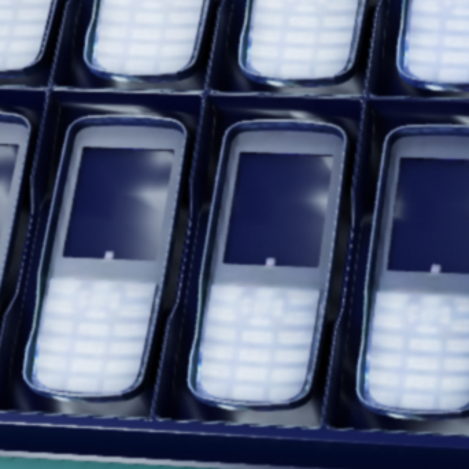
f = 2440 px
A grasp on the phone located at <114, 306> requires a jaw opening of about 5 cm.
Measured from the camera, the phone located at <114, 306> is 96 cm away.
